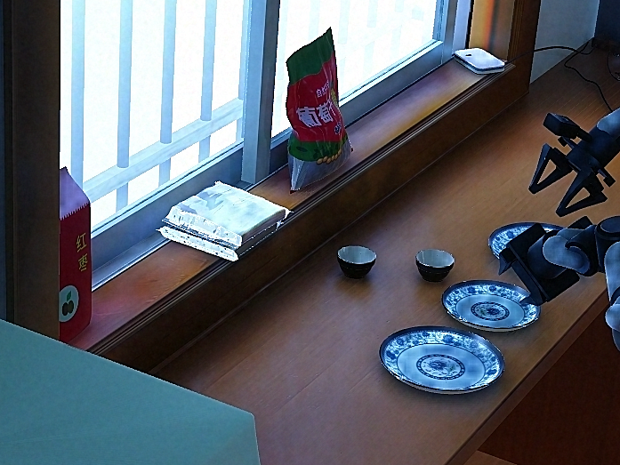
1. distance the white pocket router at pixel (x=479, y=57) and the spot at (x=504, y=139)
0.18 m
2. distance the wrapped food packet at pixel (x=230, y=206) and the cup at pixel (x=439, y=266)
0.37 m
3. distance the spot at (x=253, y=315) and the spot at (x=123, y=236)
0.23 m
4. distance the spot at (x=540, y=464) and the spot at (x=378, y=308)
1.11 m
